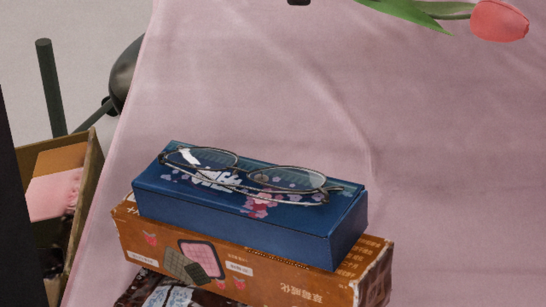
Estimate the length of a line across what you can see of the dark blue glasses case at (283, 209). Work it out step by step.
Physical size ≈ 16.7 cm
Endpoints: (145, 169), (362, 232)
Apparent size = √((362 - 145)² + (232 - 169)²) = 226 px
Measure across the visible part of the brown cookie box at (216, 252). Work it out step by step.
Physical size ≈ 21.3 cm
Endpoints: (117, 234), (391, 285)
Apparent size = √((391 - 117)² + (285 - 234)²) = 279 px
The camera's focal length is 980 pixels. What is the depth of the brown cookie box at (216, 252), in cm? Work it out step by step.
Distance = focal length · physical size / apparent size = 980 · 21.3 / 279 = 74.8 cm
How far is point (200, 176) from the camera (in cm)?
70.2
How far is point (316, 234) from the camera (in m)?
0.64
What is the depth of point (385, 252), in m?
0.66
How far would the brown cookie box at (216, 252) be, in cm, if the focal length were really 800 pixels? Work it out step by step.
Distance = focal length · physical size / apparent size = 800 · 21.3 / 279 = 61.1 cm
